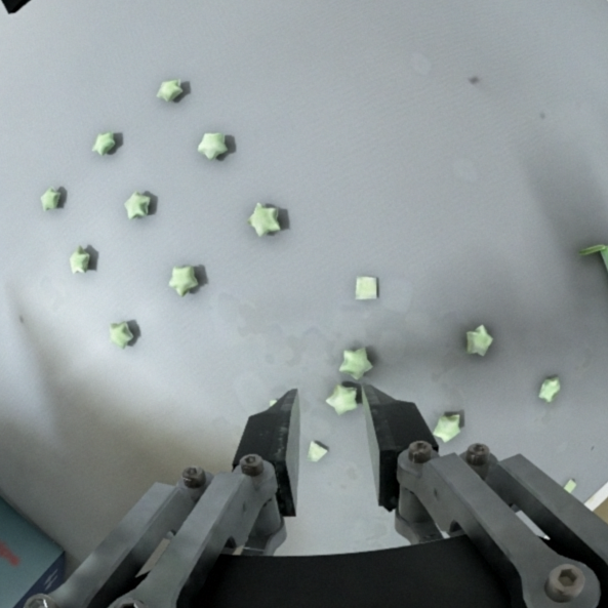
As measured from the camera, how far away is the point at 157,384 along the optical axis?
0.169 metres

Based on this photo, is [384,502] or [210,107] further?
[210,107]

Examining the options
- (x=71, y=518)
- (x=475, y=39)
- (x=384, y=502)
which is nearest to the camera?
(x=384, y=502)

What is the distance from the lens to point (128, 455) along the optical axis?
0.174m

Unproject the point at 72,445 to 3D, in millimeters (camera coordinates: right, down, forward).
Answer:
(-159, 94, 176)

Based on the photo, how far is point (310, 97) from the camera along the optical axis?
156 mm

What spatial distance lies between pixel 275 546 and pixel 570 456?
8.51 inches

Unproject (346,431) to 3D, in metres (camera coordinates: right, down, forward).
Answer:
(0.022, 0.066, 0.166)

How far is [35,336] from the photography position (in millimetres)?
172

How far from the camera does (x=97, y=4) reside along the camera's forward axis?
155 mm

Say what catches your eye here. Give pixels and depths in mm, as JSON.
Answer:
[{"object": "paper star", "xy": [268, 220], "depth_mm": 152}]

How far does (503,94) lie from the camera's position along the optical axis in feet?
0.489

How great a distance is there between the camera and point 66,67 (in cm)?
16.0

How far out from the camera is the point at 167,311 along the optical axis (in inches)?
6.55

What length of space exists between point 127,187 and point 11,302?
12.3cm

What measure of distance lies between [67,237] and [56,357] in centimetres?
7.6

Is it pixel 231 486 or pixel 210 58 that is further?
pixel 210 58

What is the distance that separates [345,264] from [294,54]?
12.5 centimetres
